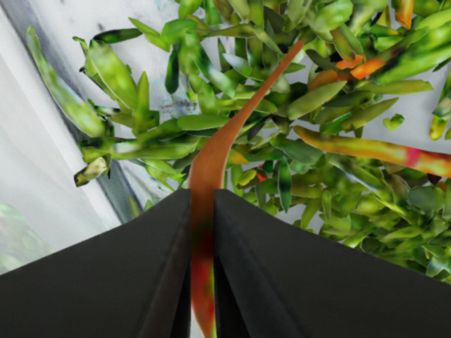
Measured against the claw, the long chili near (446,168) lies right.
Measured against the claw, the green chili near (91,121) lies left.
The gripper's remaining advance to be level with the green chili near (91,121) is 13.4 centimeters.
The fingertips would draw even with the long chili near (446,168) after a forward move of 10.0 centimeters.
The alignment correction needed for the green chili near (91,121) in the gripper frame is 5.2 centimeters to the left and 3.0 centimeters down.
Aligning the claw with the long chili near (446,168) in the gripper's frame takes 10.8 centimeters to the right and 3.9 centimeters down.
